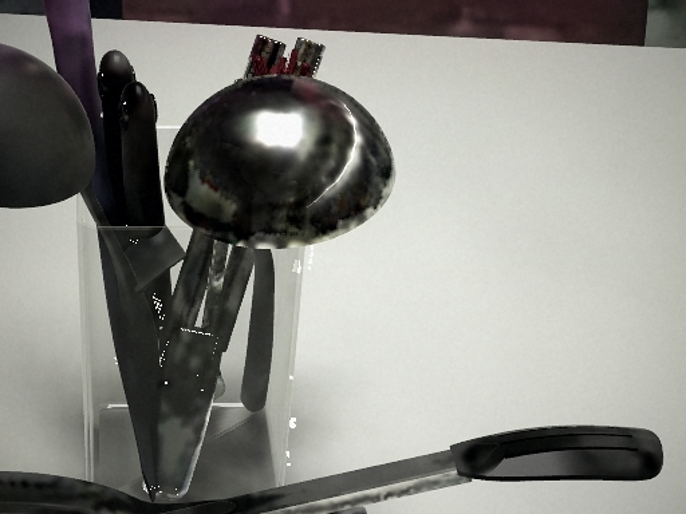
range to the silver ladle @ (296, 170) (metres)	0.674
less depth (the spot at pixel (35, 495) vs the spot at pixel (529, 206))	spot at pixel (35, 495)
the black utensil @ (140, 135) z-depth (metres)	0.838
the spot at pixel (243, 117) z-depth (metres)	0.684
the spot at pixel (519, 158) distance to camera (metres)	1.268
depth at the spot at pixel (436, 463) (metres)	0.839
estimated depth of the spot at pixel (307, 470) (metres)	0.942
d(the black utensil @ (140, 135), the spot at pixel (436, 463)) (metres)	0.199
